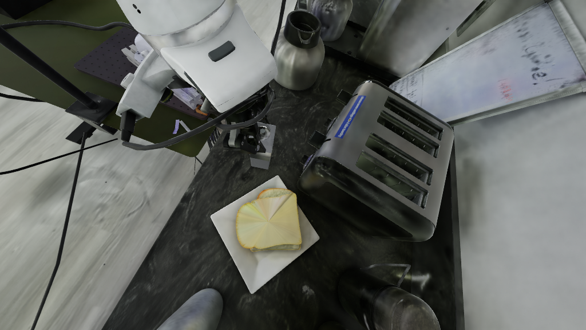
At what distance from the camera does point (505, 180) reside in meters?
0.339

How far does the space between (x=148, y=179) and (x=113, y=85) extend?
807 mm

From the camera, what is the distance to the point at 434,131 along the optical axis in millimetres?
387

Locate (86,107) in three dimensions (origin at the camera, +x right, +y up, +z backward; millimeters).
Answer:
(-642, 179, -535)

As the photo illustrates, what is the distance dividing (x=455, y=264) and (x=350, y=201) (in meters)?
0.264

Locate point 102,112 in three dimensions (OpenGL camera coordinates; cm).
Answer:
(-59.8, 16.6, -53.9)

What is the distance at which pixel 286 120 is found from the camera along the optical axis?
0.528m

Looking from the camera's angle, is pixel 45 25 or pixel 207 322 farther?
pixel 45 25

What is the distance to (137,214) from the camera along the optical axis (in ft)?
3.627

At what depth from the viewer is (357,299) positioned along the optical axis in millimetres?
314

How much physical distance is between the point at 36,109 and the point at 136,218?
43.69 inches

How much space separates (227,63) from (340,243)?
43.6cm

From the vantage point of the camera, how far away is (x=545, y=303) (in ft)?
0.798

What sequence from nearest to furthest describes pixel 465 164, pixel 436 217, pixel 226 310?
pixel 436 217
pixel 226 310
pixel 465 164

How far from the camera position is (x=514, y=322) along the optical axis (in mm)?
263

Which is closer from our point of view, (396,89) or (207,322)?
(207,322)

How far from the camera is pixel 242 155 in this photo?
464mm
